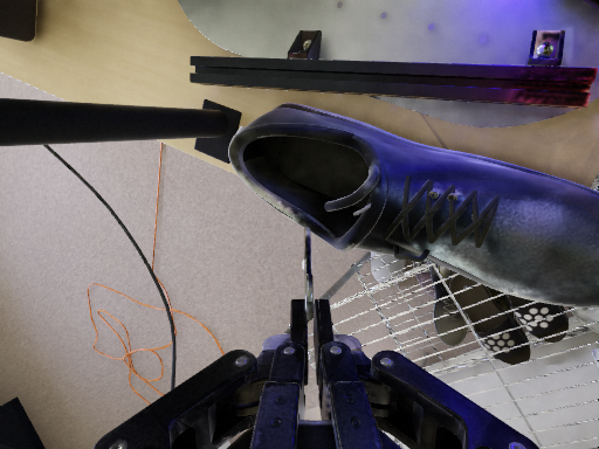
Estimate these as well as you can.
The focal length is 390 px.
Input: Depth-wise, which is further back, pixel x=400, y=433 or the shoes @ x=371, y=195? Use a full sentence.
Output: Of pixel x=400, y=433 and the shoes @ x=371, y=195, the one sitting further away is the shoes @ x=371, y=195.
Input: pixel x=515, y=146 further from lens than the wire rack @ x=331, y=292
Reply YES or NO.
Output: NO.
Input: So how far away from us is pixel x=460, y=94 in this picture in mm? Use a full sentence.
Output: Relative to the camera, pixel x=460, y=94 sits at a depth of 290 mm.
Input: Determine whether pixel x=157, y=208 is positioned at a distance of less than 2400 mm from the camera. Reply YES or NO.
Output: YES.
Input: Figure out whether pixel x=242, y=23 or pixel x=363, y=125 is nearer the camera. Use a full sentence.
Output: Comparing how far pixel x=363, y=125 and pixel x=242, y=23 are from the camera, the nearer is pixel x=363, y=125.
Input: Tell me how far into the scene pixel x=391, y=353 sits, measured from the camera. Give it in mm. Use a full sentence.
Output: Pixel x=391, y=353 is at a depth of 149 mm.
